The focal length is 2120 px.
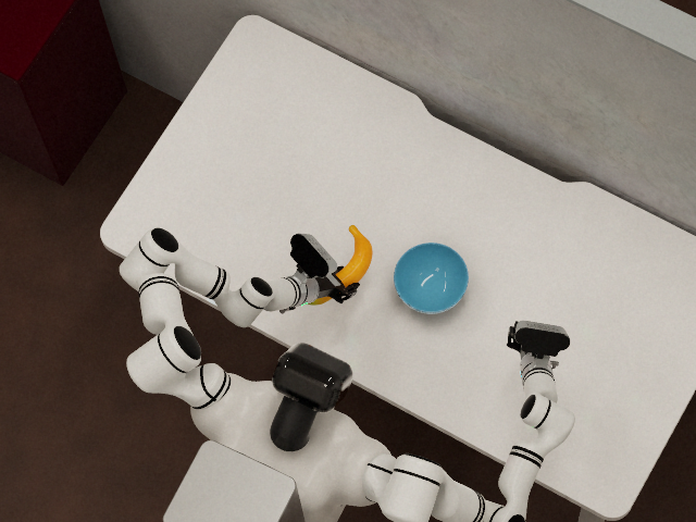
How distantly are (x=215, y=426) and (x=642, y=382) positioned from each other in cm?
97.0

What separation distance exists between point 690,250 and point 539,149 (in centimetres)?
36.9

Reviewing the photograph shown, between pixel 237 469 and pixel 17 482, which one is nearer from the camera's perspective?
pixel 237 469

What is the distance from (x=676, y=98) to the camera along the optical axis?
12.473 ft

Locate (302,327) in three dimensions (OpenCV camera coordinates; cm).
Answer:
(-9.0, 13.3, 420.3)

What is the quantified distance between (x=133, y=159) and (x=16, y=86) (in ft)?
1.89

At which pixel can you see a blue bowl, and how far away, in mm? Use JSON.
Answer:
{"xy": [431, 270], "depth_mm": 4225}

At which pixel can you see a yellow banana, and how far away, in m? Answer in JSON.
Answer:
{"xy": [347, 276], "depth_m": 4.096}

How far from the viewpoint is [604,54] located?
12.491ft

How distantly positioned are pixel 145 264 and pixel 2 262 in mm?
1459

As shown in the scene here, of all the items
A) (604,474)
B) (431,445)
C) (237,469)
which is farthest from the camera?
(431,445)

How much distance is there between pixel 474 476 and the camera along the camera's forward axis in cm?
485.1

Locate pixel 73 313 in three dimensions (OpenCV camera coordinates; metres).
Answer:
(-0.653, 0.125, 5.037)

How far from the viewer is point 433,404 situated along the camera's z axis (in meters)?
4.13

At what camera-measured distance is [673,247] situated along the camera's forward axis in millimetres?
4233

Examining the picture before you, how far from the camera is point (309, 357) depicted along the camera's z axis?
3.48 meters

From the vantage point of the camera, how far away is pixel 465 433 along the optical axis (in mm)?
4110

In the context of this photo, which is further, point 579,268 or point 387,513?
point 579,268

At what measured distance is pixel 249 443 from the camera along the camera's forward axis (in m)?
3.56
